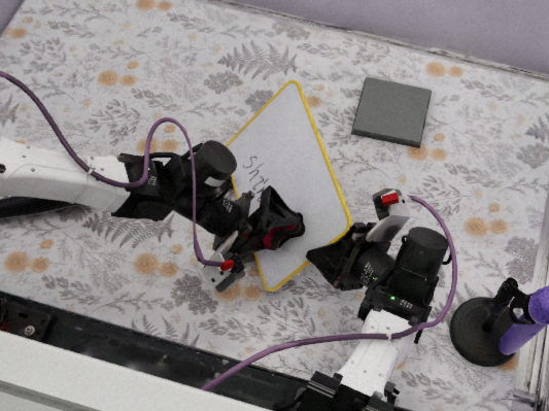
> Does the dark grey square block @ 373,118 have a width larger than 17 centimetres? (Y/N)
N.
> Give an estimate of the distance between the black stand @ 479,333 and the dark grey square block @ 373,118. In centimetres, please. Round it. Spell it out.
Forty-five centimetres.
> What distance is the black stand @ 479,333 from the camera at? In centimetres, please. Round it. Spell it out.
One hundred twenty-one centimetres.
